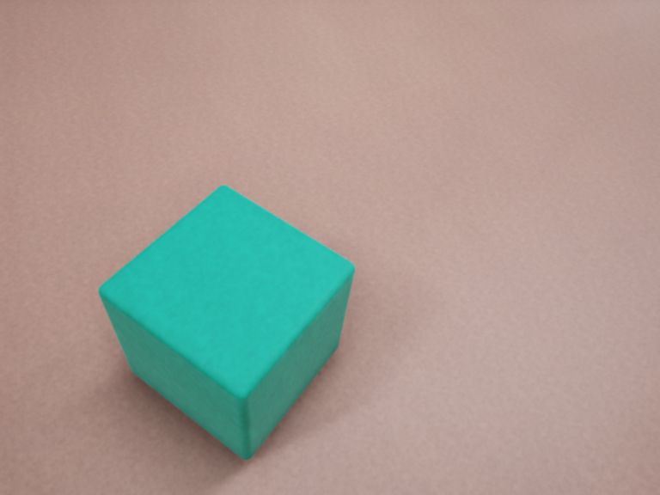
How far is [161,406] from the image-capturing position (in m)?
0.181

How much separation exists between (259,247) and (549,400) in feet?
0.374

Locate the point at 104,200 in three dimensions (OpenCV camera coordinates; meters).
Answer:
(-0.091, -0.019, 0.230)

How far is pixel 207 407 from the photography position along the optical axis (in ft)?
0.514

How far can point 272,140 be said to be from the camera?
0.260 metres

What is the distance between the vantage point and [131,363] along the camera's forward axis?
0.177 meters

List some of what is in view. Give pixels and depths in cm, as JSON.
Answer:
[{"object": "green cube", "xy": [215, 313], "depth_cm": 14.6}]

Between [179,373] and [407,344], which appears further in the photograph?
[407,344]

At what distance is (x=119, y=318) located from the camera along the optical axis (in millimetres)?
151

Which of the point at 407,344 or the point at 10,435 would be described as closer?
the point at 10,435

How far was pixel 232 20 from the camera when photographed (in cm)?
31.6

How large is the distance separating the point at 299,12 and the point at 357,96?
79 millimetres

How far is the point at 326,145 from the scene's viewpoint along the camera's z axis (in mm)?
261

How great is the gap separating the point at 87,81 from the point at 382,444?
21.6cm

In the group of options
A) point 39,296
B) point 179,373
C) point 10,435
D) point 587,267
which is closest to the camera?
point 179,373

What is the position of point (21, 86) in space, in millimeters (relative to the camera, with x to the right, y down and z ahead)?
(-145, -75, 267)

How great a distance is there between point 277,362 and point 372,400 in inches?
2.35

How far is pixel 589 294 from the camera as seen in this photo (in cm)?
22.4
